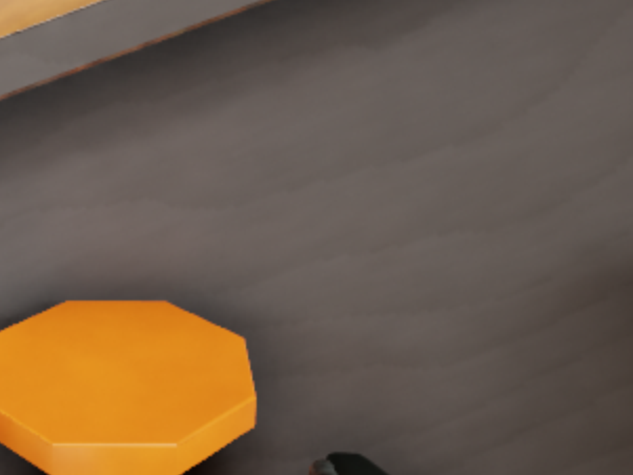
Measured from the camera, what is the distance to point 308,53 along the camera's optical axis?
0.093 m

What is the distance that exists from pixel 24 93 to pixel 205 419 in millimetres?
32

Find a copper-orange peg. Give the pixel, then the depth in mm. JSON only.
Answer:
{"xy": [169, 389], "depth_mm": 81}

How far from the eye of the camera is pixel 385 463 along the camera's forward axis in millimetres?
99

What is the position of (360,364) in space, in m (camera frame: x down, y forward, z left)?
(0.011, 0.098, -0.004)

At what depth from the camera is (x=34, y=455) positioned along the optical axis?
7.5 centimetres

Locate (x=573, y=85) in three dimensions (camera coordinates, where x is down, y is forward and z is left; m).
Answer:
(-0.013, 0.097, -0.021)

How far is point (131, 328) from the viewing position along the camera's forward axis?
0.088 metres

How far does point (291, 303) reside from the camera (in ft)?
0.315

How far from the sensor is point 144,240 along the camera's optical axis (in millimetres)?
93

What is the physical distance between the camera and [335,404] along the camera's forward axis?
0.321ft

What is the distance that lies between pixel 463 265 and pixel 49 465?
4.1cm

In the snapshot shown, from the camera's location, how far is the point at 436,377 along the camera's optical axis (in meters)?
0.099
